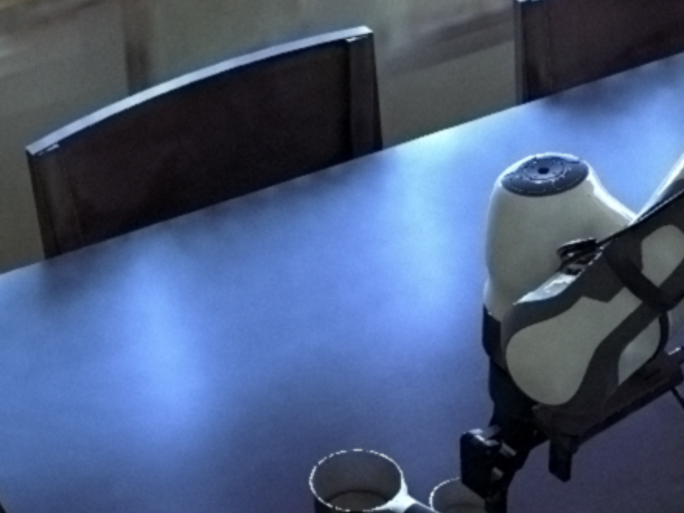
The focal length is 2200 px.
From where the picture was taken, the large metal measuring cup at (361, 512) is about 2.01 metres away.
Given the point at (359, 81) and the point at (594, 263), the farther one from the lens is the point at (359, 81).
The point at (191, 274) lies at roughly 2.40 metres from the camera.
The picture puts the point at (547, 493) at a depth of 2.10 metres.
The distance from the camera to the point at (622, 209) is 1.73 metres.
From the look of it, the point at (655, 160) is 2.56 metres from the camera.
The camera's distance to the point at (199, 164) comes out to 2.54 metres.
